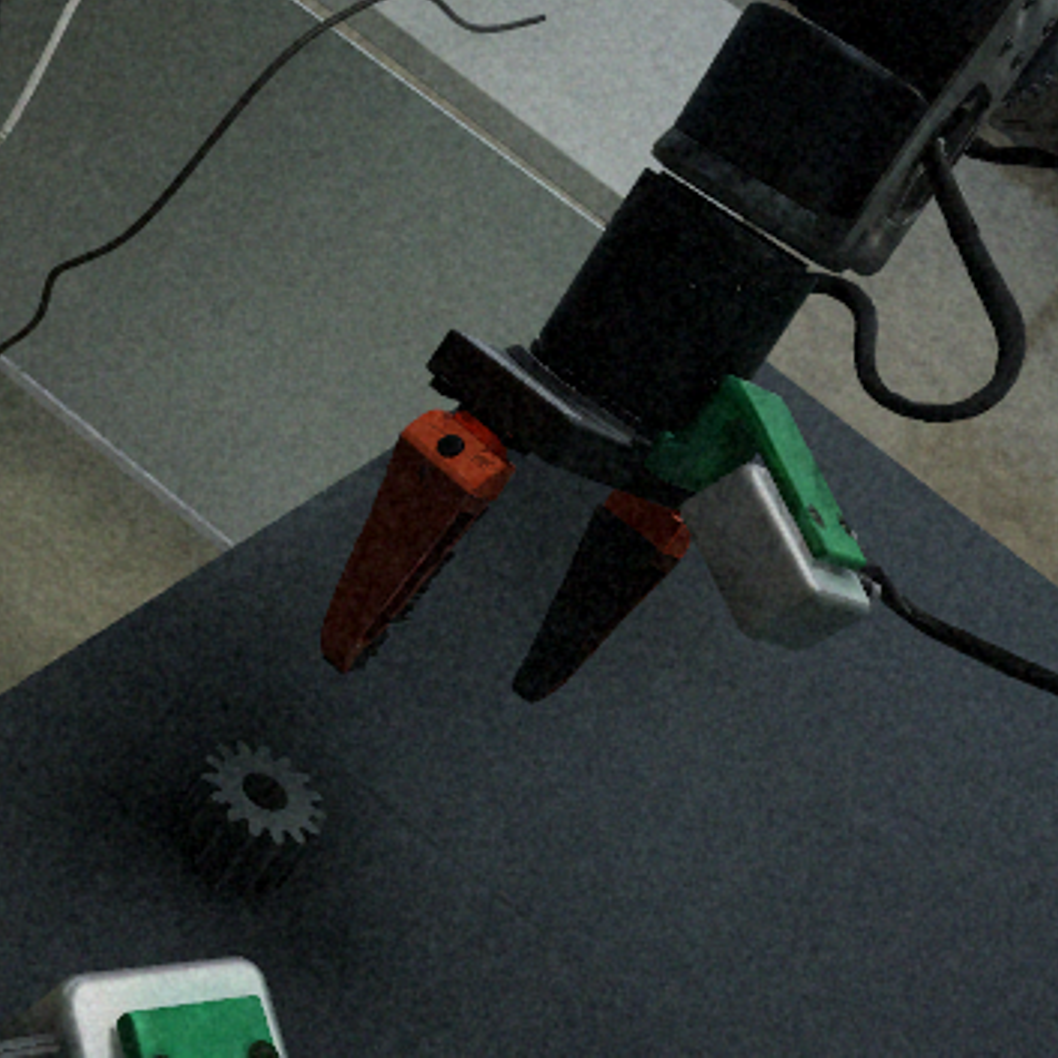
The width across the gray gear works out to 1.7 inches.
